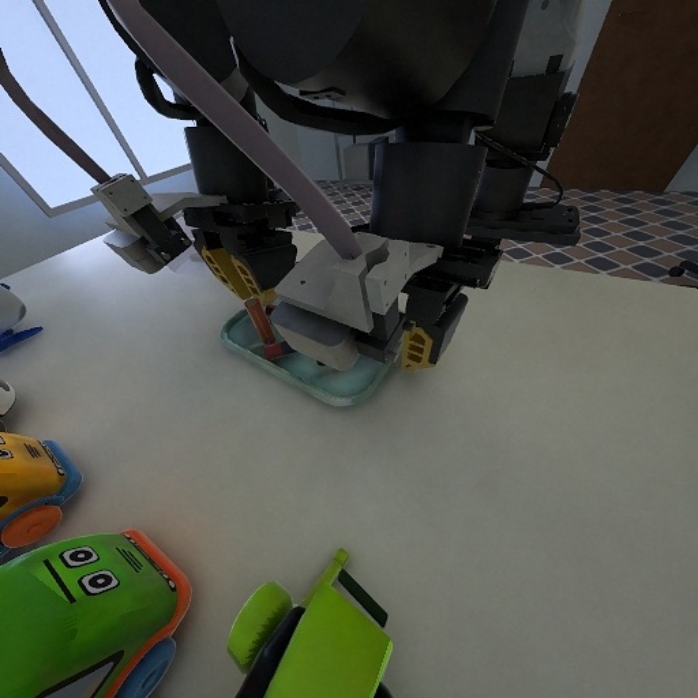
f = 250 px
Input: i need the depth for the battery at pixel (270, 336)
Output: 24.5 centimeters
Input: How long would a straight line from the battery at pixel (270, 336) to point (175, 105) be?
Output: 16.4 centimeters
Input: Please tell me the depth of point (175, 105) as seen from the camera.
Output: 14.5 centimeters
